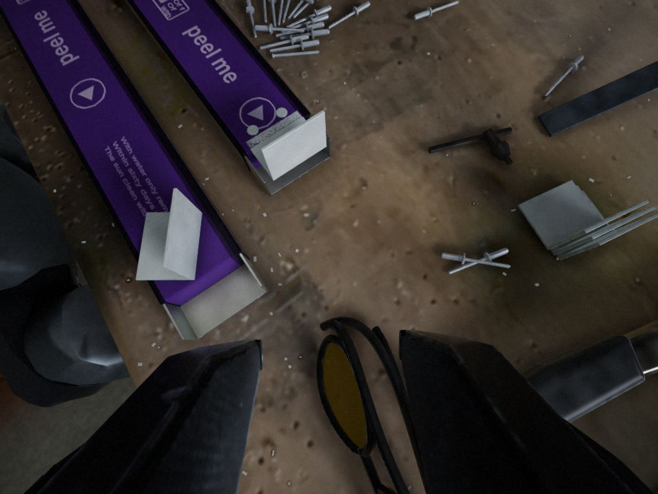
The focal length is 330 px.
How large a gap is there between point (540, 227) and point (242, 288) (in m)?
0.195

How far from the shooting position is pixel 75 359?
27.2 centimetres

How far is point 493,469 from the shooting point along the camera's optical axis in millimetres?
31

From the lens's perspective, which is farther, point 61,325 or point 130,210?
point 61,325

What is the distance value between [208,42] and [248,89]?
5.3 centimetres

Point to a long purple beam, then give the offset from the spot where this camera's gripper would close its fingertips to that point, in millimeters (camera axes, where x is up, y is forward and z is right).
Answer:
(273, 134), offset (96, 143, -37)

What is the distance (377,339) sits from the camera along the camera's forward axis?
184 millimetres

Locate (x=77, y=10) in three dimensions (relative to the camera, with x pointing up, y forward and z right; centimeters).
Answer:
(18.1, 25.3, -19.3)

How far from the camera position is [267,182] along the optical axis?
0.758 ft

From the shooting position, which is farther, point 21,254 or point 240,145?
point 21,254

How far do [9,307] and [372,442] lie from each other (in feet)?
1.053

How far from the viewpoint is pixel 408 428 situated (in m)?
0.173

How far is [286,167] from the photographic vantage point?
0.679ft

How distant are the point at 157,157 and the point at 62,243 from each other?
7.12 inches

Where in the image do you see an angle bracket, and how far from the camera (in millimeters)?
[160,241], 197 millimeters

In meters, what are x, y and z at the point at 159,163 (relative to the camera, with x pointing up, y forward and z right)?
(0.054, 0.214, -0.110)

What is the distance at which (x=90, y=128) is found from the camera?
0.223 m

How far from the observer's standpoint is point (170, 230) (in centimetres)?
16.4

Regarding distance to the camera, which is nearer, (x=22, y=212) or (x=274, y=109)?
(x=274, y=109)

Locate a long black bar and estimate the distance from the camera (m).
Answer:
(549, 119), 0.237 m

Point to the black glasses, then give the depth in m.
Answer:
[355,423], 0.175 m
